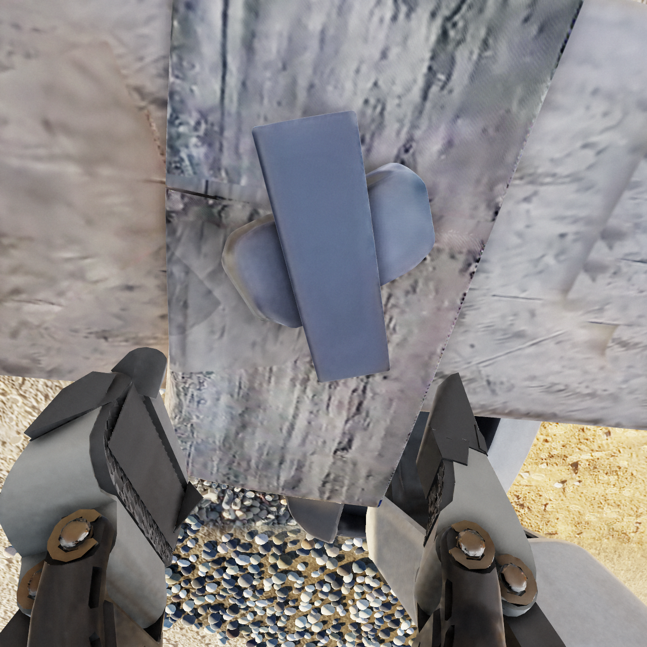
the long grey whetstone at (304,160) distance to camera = 0.189 meters.
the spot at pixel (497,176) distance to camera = 0.238 meters.
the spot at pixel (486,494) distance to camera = 0.092 meters.
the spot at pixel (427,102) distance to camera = 0.218 meters.
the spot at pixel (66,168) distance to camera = 0.255 meters.
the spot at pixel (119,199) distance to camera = 0.266 meters.
